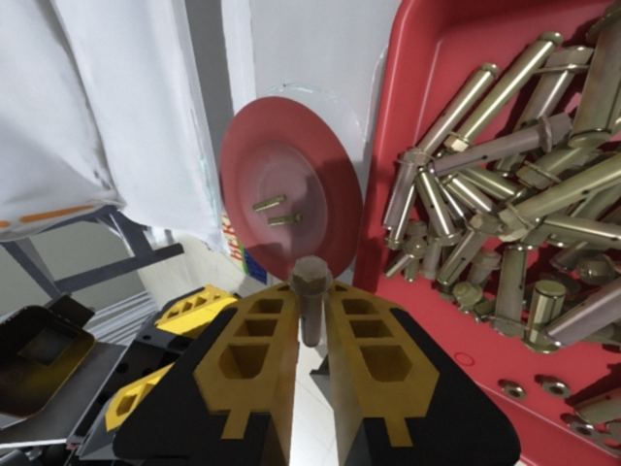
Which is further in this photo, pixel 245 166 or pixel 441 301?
pixel 245 166

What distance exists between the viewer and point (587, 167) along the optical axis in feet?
0.313

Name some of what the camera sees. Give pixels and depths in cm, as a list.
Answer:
- white sack (158, 82): 18.5 cm
- metal bolt (308, 284): 7.2 cm

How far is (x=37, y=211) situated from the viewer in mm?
198

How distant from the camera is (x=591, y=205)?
101mm

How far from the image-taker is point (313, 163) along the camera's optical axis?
0.584ft

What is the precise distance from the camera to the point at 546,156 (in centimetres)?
9.9

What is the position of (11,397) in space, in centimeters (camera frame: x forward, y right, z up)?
(8.4, -13.5, -7.4)

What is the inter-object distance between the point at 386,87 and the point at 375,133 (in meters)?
0.025

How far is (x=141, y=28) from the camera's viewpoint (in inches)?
6.59

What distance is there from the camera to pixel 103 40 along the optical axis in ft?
0.563

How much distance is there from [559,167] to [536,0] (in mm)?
83

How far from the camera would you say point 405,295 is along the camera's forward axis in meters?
0.196

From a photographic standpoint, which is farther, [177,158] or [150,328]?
[177,158]

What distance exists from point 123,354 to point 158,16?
0.277 m

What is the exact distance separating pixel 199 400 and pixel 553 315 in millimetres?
184

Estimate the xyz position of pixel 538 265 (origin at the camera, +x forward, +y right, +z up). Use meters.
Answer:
(0.131, 0.159, -0.023)

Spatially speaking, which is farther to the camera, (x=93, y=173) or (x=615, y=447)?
(x=93, y=173)
